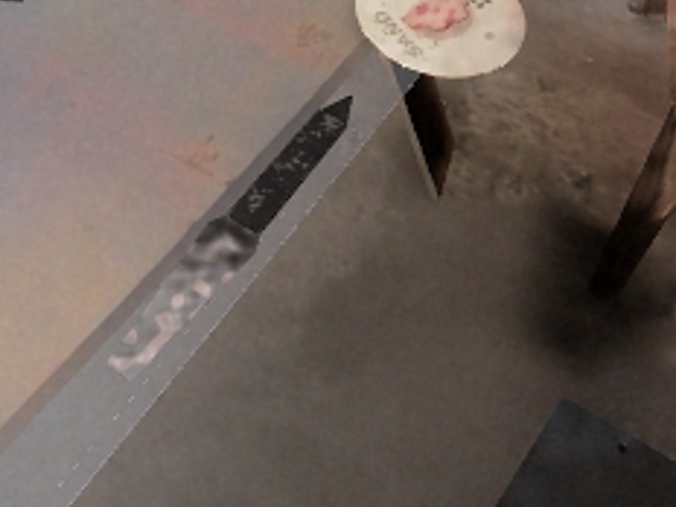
**How far does the dark pointed knife at column 231, row 234 sit from the round cream disc at column 435, row 50?**
0.17 m.

**Checking: how far is the round cream disc at column 435, row 50 from my camera right now?**
0.84 m.

**Tell me the distance from the viewpoint to the dark pointed knife at column 231, row 234.**
0.75 m.

**Camera-to-surface at column 557, row 470 range?**
1.27 m.

